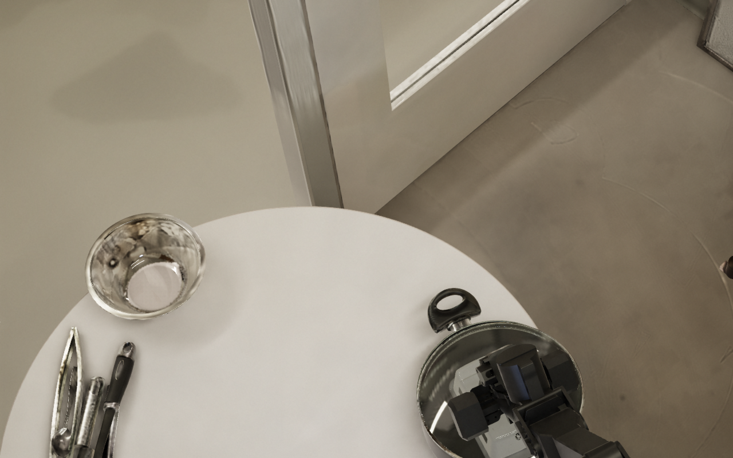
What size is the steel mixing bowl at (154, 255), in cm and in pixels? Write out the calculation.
Actual size ≈ 20.1 cm
Edge pixels: (84, 266), (205, 266)
Size in the image = 205 - 84 = 121 px
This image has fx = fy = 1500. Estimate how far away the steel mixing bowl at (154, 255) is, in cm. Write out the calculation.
Depth = focal length * actual size / size in the image = 1500 * 20.1 / 121 = 249.2 cm
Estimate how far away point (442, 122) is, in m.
3.348
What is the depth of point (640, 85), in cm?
352.2
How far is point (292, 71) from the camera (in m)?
2.779
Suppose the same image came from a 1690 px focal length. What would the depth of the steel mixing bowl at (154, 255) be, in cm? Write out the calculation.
Depth = focal length * actual size / size in the image = 1690 * 20.1 / 121 = 280.7 cm
